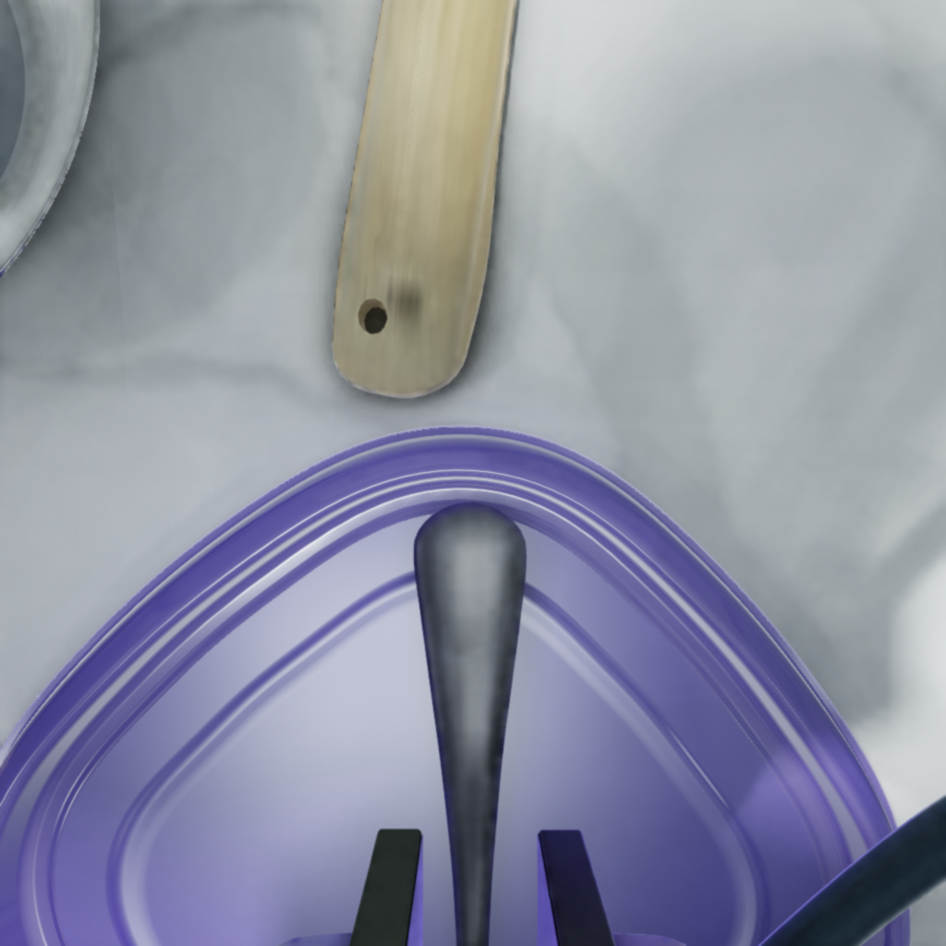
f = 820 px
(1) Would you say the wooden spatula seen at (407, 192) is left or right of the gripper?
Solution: left
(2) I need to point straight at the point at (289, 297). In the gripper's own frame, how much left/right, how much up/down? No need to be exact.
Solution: The in-plane displacement from the gripper axis to the point at (289, 297) amounts to 4 cm to the left and 10 cm up.
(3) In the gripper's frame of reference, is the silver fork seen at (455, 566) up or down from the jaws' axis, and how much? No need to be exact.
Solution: The gripper should go 5 cm up.
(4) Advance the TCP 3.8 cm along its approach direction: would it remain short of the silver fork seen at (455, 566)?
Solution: Nope.
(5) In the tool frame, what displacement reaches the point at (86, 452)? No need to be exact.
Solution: The gripper should go 8 cm to the left, 7 cm up and 3 cm forward.
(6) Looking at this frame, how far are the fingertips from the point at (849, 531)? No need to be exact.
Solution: About 10 cm.
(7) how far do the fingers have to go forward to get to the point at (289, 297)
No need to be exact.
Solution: 3 cm along the approach axis.
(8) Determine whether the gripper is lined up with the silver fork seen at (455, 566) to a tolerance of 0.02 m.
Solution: Nope.
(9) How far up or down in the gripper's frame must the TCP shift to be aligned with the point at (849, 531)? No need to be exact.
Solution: Shift 6 cm up.
